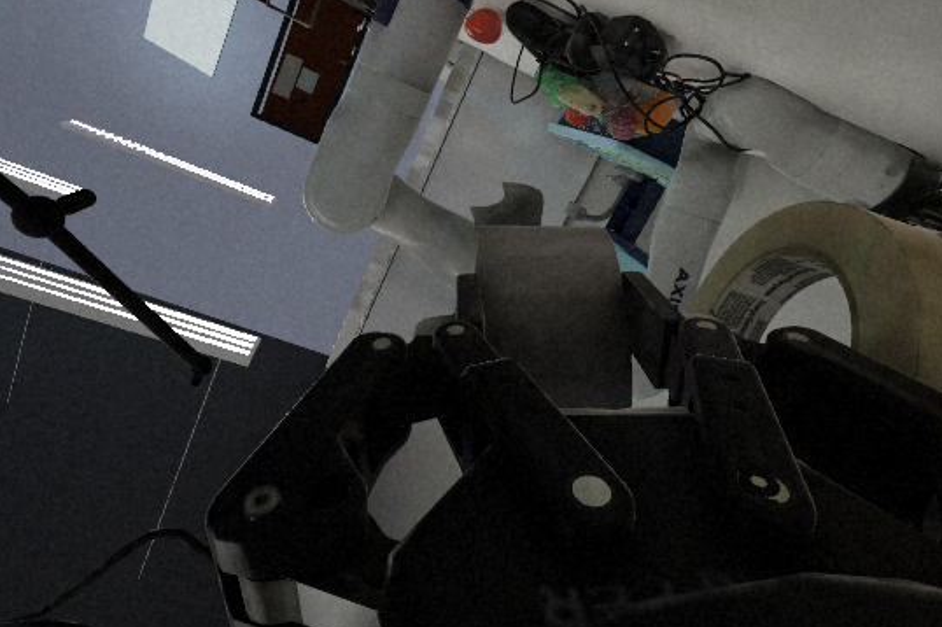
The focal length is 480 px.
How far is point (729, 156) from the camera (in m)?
0.572
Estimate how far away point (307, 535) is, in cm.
6.9
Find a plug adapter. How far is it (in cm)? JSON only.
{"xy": [648, 51], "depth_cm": 51.3}
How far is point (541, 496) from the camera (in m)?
0.070
